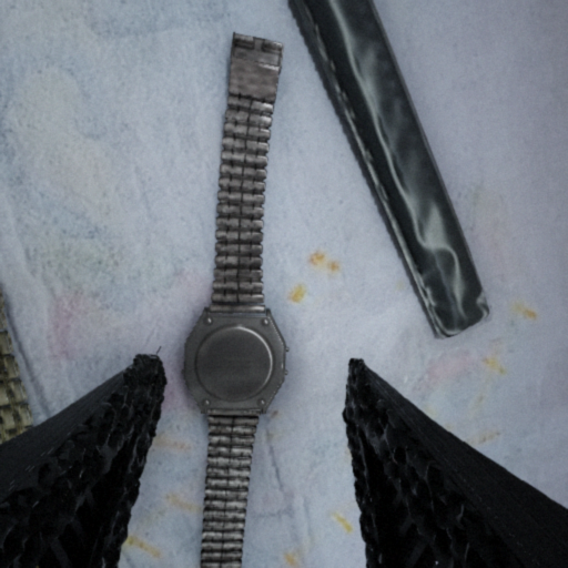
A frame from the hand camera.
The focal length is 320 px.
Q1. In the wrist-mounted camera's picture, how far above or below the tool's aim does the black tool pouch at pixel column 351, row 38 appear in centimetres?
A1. Up: 8.8 cm.

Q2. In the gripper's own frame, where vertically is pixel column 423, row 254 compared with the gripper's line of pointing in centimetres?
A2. Up: 2.5 cm.

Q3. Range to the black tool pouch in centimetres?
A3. Around 9.9 cm.

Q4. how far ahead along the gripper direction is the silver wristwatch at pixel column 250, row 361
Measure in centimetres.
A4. Around 1.1 cm.

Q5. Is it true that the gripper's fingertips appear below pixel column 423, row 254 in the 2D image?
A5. Yes.

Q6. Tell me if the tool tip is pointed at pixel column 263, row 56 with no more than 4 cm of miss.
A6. No.

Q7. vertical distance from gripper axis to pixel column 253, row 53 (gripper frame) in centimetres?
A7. Up: 8.5 cm.

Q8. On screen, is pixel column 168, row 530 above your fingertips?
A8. No.

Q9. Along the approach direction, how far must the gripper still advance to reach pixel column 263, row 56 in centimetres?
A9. Around 5.8 cm.

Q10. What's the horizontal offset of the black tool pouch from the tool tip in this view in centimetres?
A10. Right: 3.1 cm.

